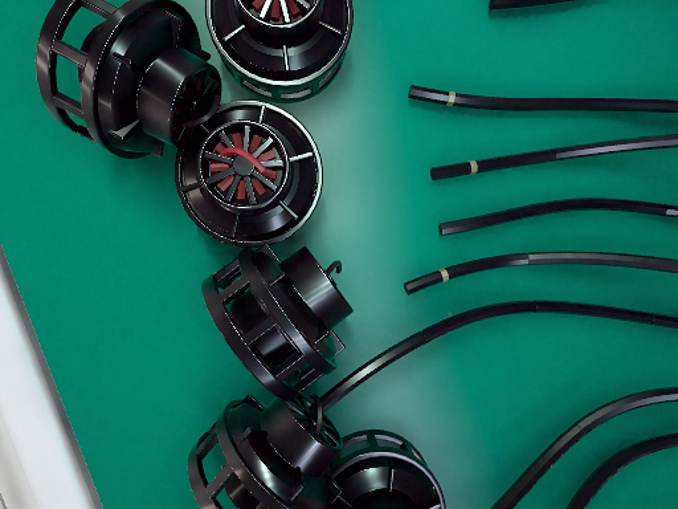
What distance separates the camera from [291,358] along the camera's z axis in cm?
8.8

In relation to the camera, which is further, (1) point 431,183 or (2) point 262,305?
(1) point 431,183

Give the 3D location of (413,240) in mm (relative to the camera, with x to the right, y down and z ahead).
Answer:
(24, -4, 125)

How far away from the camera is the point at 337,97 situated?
0.121 meters

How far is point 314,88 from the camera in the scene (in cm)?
11.3

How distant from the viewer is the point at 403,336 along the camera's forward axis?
0.125 metres

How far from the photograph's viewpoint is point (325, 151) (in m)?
0.121

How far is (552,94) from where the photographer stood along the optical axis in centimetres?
12.8

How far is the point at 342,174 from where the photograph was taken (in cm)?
12.2

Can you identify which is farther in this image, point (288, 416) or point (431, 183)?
point (431, 183)

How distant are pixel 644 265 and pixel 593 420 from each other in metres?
0.048

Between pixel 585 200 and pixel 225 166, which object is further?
pixel 585 200

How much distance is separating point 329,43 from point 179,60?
0.038 m

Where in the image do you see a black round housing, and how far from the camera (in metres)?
(269, 192), 0.099 metres

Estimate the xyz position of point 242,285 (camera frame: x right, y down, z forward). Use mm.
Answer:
(-21, 7, 88)

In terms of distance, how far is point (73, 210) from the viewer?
11.5 centimetres

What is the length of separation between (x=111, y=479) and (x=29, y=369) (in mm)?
40

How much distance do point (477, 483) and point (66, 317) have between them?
0.137 meters
